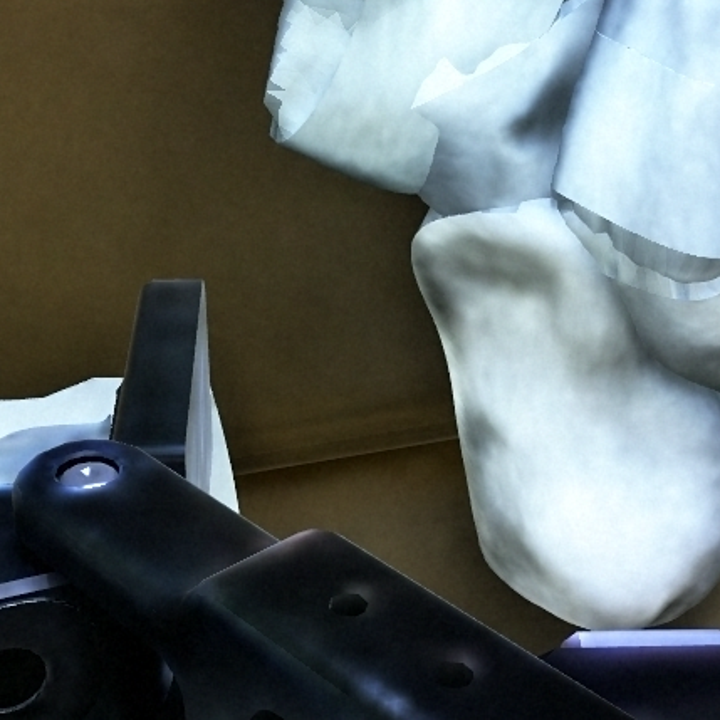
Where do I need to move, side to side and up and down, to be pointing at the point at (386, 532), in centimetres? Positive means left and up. (+1.3, -12.0)
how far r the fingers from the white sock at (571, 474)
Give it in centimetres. 11.9
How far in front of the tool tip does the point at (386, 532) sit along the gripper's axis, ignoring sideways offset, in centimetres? 13.0
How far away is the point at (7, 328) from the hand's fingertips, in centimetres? 19.7
